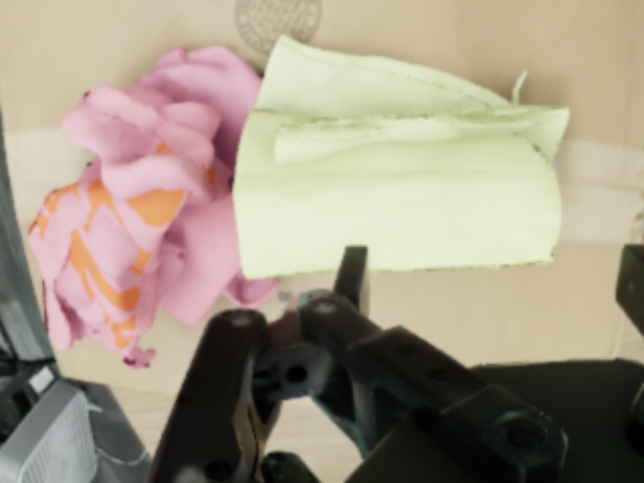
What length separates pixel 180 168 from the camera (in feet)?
0.779

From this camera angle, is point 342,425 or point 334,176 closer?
point 342,425

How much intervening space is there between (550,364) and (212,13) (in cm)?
26.9

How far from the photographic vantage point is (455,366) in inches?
3.21

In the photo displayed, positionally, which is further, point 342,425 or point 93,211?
point 93,211

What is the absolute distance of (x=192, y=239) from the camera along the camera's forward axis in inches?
11.55

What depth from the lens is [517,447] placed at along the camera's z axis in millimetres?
61

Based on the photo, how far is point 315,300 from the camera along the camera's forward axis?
0.371ft

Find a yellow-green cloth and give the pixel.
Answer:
(404, 166)

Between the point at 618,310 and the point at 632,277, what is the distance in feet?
0.678

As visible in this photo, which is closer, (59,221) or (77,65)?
(59,221)

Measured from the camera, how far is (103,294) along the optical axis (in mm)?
249

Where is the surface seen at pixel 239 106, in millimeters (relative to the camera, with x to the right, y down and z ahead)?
(-50, -77, 283)

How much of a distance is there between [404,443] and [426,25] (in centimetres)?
24.3

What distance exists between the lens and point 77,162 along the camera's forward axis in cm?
32.5

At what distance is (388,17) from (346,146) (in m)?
0.087

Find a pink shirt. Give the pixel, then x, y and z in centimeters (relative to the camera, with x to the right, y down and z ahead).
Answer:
[162,176], at (-7.9, -3.0, 23.8)

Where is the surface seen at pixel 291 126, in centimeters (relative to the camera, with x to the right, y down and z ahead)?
(-1.5, -5.3, 22.9)

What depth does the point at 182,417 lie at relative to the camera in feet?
0.276
